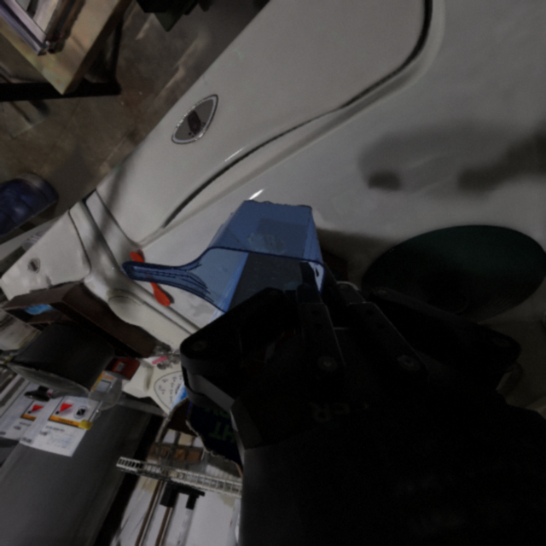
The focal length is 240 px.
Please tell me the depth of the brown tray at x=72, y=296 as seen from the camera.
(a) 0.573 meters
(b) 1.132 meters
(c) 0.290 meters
(a)
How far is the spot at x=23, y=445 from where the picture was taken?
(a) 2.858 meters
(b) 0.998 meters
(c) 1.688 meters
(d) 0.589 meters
(b)
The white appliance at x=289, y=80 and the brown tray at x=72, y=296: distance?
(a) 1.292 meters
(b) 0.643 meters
(b)
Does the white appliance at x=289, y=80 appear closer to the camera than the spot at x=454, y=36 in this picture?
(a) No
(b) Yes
(a)
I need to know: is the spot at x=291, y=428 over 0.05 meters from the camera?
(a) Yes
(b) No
(a)
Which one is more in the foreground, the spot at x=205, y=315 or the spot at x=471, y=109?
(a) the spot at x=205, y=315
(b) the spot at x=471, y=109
(b)
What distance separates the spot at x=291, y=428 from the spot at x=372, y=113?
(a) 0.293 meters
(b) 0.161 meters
(a)
